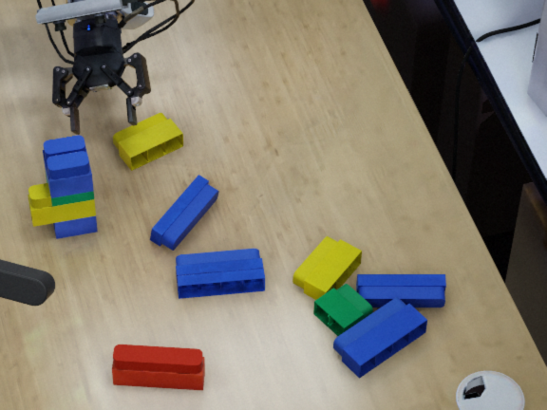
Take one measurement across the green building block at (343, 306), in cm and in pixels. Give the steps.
Real size ≈ 6.7 cm
Edges: (322, 321), (360, 295)
Size in the image = √((360 - 322)² + (321 - 295)²) = 46 px
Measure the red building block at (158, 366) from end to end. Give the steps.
Real size ≈ 12.7 cm
Edges: (113, 364), (204, 369)
Size in the image = √((204 - 113)² + (369 - 364)²) = 91 px
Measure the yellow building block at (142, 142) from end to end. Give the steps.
Real size ≈ 10.1 cm
Edges: (118, 154), (177, 126)
Size in the image = √((177 - 118)² + (154 - 126)²) = 65 px
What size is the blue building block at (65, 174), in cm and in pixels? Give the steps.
Real size ≈ 6.4 cm
Edges: (47, 177), (91, 170)
Size in the image = √((91 - 47)² + (177 - 170)²) = 45 px
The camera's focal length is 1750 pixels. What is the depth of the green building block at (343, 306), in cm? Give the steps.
Depth = focal length · real size / size in the image = 1750 · 6.7 / 46 = 254.9 cm
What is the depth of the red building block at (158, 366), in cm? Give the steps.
Depth = focal length · real size / size in the image = 1750 · 12.7 / 91 = 244.2 cm
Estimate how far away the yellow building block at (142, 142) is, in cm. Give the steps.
Depth = focal length · real size / size in the image = 1750 · 10.1 / 65 = 271.9 cm
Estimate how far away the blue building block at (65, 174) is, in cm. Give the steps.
Depth = focal length · real size / size in the image = 1750 · 6.4 / 45 = 248.9 cm
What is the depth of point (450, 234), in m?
2.610
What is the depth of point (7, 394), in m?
2.446
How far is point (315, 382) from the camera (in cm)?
244.6
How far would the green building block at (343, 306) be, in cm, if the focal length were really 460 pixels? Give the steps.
Depth = focal length · real size / size in the image = 460 · 6.7 / 46 = 67.0 cm
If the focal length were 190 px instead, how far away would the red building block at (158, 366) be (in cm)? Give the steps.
Depth = focal length · real size / size in the image = 190 · 12.7 / 91 = 26.5 cm
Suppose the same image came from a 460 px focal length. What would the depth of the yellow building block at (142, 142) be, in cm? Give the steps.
Depth = focal length · real size / size in the image = 460 · 10.1 / 65 = 71.5 cm
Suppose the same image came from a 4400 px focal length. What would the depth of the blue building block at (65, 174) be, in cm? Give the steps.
Depth = focal length · real size / size in the image = 4400 · 6.4 / 45 = 625.8 cm
